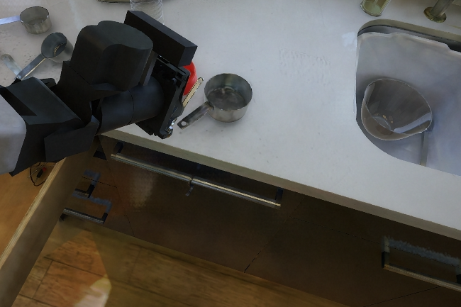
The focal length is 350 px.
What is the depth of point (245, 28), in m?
0.792
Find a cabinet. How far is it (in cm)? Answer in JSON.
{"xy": [331, 259], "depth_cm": 88.5}
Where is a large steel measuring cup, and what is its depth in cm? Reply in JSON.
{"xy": [221, 88], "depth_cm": 68.0}
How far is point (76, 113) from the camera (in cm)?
34.7
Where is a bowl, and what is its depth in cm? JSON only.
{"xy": [382, 94], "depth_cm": 93.4}
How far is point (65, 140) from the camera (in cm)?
31.7
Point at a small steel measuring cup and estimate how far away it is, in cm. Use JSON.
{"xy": [36, 20], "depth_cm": 75.1}
